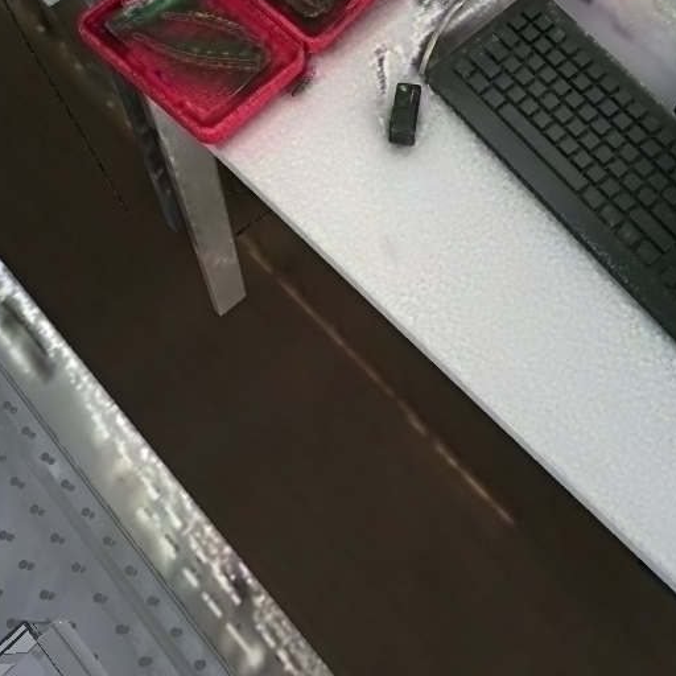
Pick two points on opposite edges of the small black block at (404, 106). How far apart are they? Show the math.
Actual span ≈ 5.5 cm
Edges: (400, 143), (408, 83)
Apparent span = √((408 − 400)² + (143 − 83)²) = 61 px
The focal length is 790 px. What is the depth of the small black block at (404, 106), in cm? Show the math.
Depth = focal length × actual span / apparent span = 790 × 5.5 / 61 = 71.2 cm
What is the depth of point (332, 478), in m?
1.295
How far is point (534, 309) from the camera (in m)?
0.666
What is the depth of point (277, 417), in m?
1.338
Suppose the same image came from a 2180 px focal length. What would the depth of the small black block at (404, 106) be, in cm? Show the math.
Depth = focal length × actual span / apparent span = 2180 × 5.5 / 61 = 196.6 cm
